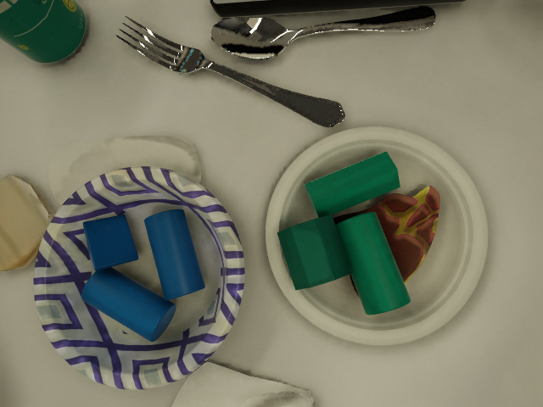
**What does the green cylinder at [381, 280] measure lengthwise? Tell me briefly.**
About 6.0 cm, I think.

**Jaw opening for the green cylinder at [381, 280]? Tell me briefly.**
About 2.8 cm, judging by the image.

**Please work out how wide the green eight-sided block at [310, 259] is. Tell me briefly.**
About 3.8 cm.

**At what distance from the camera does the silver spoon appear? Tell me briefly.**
Estimated at 28.3 cm.

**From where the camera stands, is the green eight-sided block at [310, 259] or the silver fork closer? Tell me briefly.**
The green eight-sided block, by the look of it.

